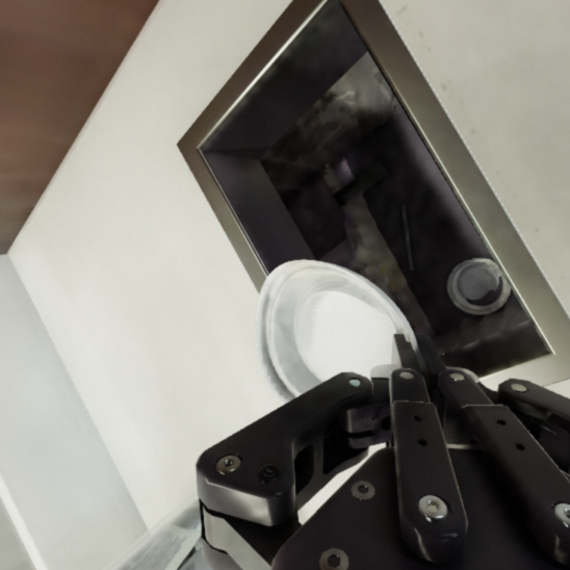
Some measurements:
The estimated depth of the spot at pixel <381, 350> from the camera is 16.9 centimetres.
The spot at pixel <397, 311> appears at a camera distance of 14.2 centimetres.
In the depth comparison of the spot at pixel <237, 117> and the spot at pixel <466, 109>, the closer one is the spot at pixel <466, 109>.
